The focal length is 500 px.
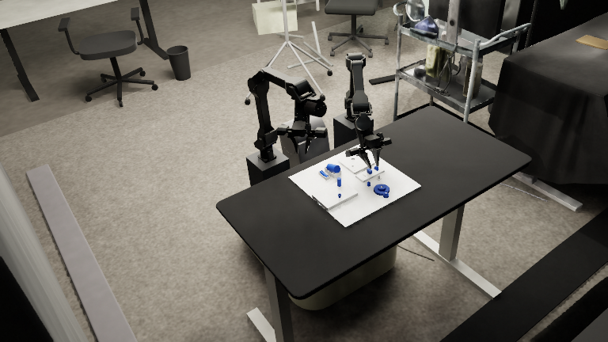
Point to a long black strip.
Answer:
[554,286]

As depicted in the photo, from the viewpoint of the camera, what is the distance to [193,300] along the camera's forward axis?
2626mm

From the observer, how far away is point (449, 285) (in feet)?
8.523

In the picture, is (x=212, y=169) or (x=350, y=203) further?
(x=212, y=169)

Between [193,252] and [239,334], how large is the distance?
658 millimetres

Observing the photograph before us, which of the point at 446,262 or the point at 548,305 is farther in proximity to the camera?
the point at 446,262

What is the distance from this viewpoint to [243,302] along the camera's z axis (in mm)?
2597

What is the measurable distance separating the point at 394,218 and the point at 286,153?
2.641ft

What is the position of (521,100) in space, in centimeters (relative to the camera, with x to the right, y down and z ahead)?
(127.5, -41.6, 292.3)

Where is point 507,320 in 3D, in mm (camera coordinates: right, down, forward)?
(976, 718, 2395)

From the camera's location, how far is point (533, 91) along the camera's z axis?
2.830 m

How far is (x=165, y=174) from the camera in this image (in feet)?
11.600

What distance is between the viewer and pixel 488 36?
2.779 m

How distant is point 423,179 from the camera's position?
6.623ft

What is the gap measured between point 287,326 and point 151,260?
1140mm

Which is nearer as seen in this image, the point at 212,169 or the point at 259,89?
the point at 259,89

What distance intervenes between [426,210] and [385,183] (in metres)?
0.212

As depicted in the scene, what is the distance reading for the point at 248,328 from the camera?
8.081ft
